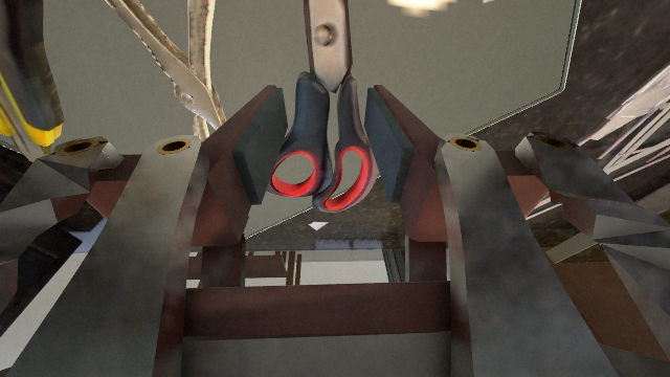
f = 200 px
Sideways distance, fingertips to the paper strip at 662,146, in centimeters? right by 33.5 cm
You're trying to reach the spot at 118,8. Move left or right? left
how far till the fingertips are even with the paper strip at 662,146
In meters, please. 0.069 m
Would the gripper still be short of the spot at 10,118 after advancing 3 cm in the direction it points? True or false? true
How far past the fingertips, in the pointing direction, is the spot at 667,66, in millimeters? 64 mm
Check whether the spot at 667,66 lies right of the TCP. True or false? true
